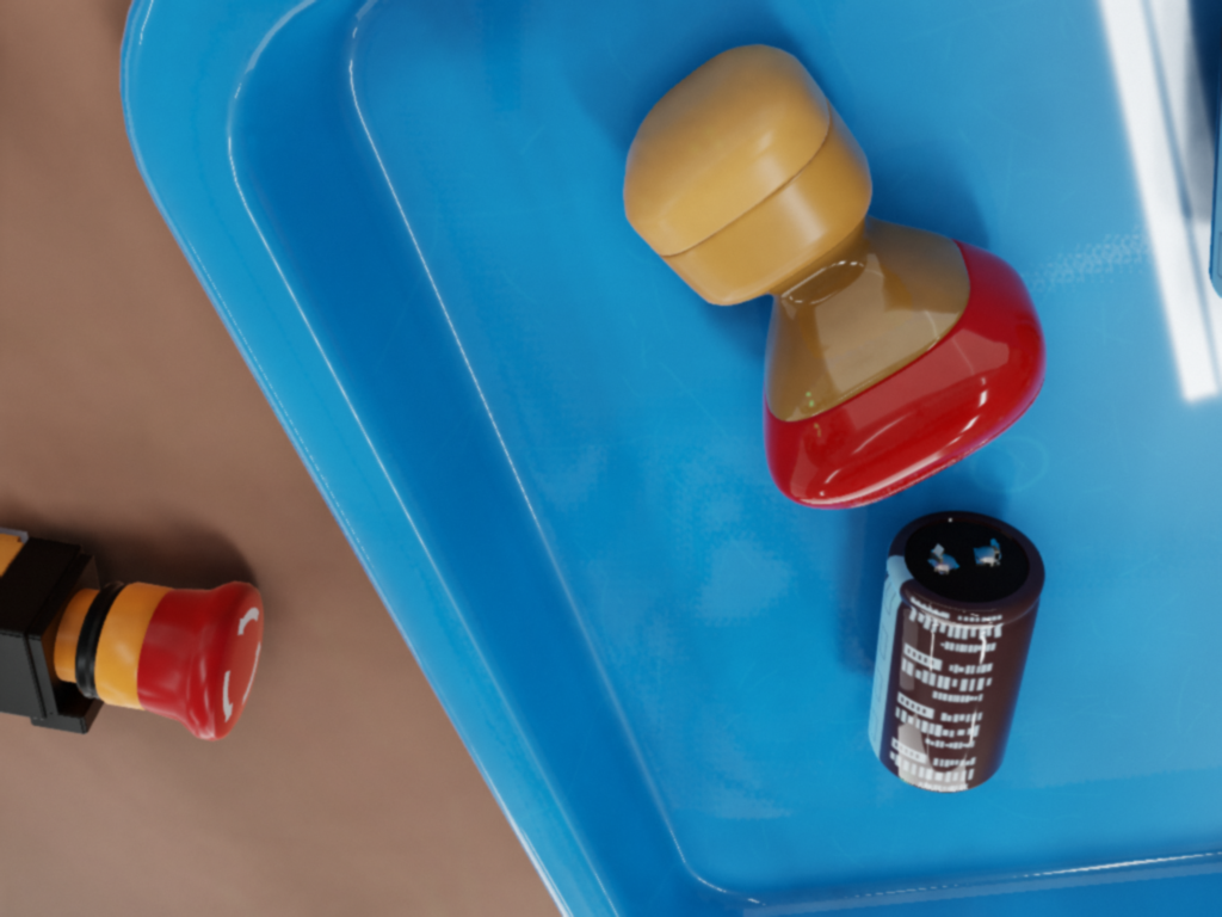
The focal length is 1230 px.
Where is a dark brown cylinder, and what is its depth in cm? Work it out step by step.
Location: (918, 706)
Opposite edges: (916, 786), (978, 512)
Span in the image = sqrt((978 - 916)^2 + (786 - 512)^2) = 281 px
Real span ≈ 6.7 cm
Depth = focal length * real span / span in the image = 1230 * 6.7 / 281 = 29.3 cm
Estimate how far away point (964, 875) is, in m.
0.36
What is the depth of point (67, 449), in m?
0.28
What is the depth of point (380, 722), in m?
0.34
